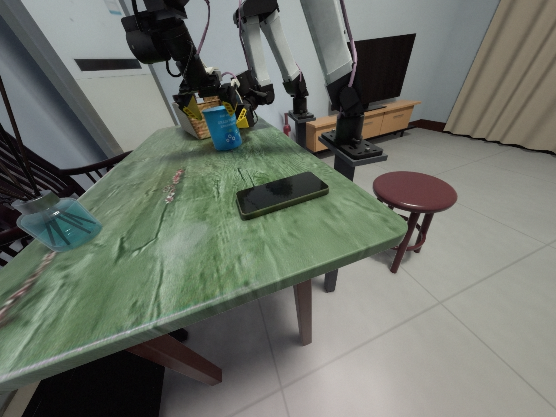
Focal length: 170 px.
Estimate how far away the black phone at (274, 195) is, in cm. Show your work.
Actual span ≈ 16.1 cm
Edge pixels: (238, 207), (322, 180)
Span in pixels = √((322 - 238)² + (207 - 180)²) = 88 px
Depth = focal length × actual span / span in pixels = 170 × 16.1 / 88 = 31.1 cm
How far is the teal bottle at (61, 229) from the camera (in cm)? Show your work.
Actual span ≈ 7.1 cm
Edge pixels: (51, 206), (70, 249)
Span in pixels = √((70 - 51)² + (249 - 206)²) = 47 px
Depth = focal length × actual span / span in pixels = 170 × 7.1 / 47 = 25.7 cm
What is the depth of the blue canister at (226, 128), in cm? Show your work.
Actual span ≈ 8.9 cm
Edge pixels: (209, 133), (236, 126)
Span in pixels = √((236 - 209)² + (133 - 126)²) = 28 px
Depth = focal length × actual span / span in pixels = 170 × 8.9 / 28 = 54.0 cm
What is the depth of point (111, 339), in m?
0.168
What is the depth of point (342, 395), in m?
0.622
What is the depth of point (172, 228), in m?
0.291
